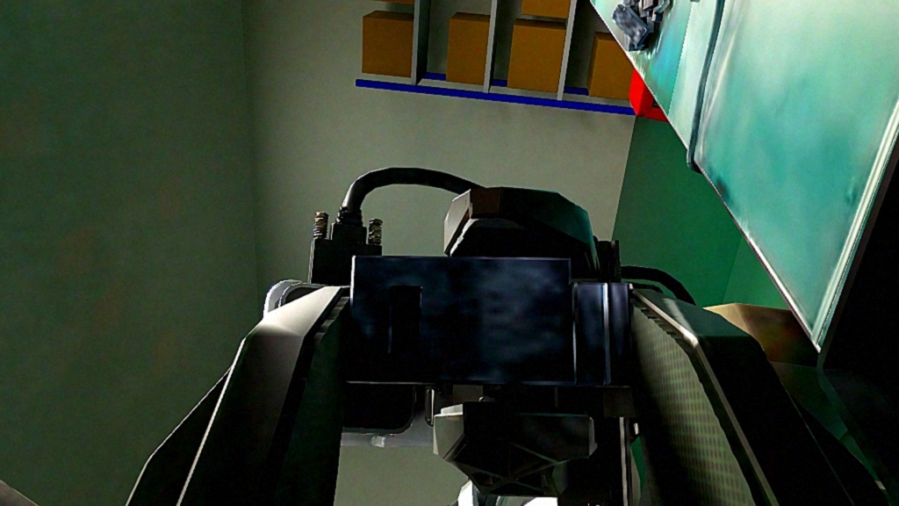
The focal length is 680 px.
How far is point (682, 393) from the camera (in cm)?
7.9
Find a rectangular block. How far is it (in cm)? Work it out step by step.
Location: (546, 329)
Edges: (349, 318), (631, 323)
Span in pixels = sqrt((631 - 349)^2 + (323 - 318)^2) = 282 px
Physical span ≈ 4.1 cm
Distance from the camera = focal length * physical span / span in pixels = 680 * 4.1 / 282 = 9.9 cm
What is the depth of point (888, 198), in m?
0.18
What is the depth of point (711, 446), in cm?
7.0
